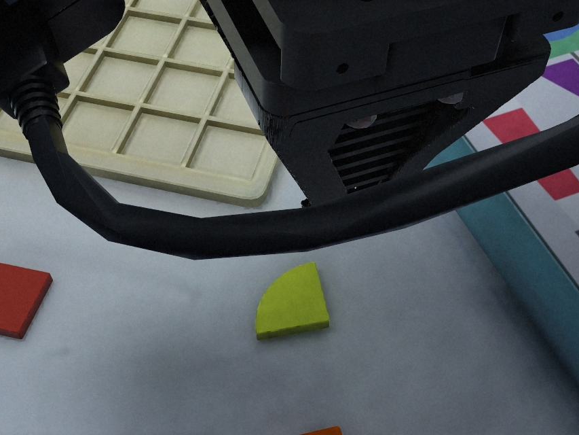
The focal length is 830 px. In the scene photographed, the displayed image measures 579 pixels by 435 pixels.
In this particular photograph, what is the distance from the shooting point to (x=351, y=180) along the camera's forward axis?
8.53 inches

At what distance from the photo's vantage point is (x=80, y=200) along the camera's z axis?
0.132 metres

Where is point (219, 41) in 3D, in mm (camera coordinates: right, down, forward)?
(-32, -81, 384)

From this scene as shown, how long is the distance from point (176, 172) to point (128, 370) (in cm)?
8.4

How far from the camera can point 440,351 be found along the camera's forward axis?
283 mm

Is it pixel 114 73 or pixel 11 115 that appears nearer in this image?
pixel 11 115

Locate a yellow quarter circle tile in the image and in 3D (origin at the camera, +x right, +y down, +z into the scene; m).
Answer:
[305,300], at (0.006, 0.029, 0.292)

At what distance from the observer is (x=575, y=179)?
28.1cm

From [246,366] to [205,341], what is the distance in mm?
18

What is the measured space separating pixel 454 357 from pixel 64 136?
184 mm

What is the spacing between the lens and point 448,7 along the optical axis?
0.476 ft

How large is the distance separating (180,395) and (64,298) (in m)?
0.060

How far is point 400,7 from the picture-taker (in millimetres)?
143

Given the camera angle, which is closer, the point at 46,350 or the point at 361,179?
the point at 361,179

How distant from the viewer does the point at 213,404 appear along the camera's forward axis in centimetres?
27.4

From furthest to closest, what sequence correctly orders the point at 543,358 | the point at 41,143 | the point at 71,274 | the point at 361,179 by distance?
the point at 71,274
the point at 543,358
the point at 361,179
the point at 41,143

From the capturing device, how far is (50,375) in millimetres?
283

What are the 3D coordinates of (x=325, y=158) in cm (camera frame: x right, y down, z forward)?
(0.8, -1.3, 18.6)
